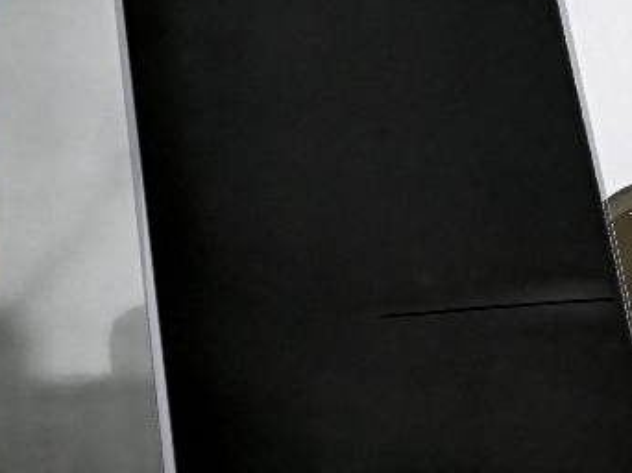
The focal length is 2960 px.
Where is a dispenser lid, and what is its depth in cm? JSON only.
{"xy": [438, 220], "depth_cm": 82.1}
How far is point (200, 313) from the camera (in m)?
0.796
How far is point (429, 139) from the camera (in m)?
0.836
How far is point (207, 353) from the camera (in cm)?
78.9
